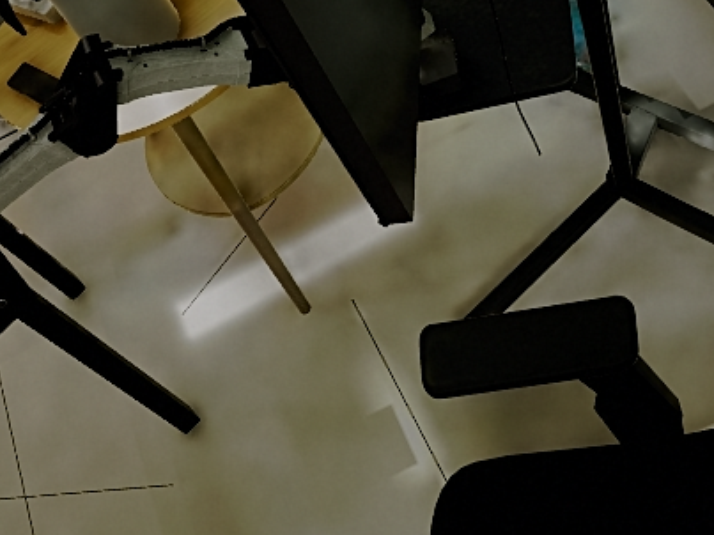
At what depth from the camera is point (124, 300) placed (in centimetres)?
224.5

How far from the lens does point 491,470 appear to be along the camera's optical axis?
137.9 centimetres

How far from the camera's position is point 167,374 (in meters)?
2.127

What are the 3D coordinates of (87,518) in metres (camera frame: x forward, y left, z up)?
(2.035, 0.539, -0.502)

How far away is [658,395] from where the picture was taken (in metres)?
1.293

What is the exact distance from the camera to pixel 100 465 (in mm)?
2080

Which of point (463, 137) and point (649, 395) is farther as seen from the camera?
point (463, 137)

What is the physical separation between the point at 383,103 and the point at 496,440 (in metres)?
1.089

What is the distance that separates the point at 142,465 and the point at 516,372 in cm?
111.4

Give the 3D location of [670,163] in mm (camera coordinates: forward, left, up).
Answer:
(1996, -588, 195)

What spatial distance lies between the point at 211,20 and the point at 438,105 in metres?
0.375

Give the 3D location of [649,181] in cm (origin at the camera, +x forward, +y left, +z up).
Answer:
(199.3, -54.8, 16.1)

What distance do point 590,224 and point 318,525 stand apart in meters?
0.738

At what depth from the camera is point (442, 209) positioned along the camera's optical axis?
210.2 cm

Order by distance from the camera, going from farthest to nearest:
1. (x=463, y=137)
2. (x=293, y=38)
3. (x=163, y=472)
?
(x=463, y=137) > (x=163, y=472) > (x=293, y=38)

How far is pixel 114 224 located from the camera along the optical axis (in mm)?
2350

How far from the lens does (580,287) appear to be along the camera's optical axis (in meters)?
1.940

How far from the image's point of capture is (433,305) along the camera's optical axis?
6.606 feet

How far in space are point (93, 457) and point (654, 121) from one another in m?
1.277

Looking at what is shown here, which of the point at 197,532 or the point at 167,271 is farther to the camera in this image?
the point at 167,271

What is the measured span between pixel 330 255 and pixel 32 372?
0.714m

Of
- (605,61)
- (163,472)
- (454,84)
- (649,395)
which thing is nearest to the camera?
(649,395)

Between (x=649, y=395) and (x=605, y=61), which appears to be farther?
(x=605, y=61)
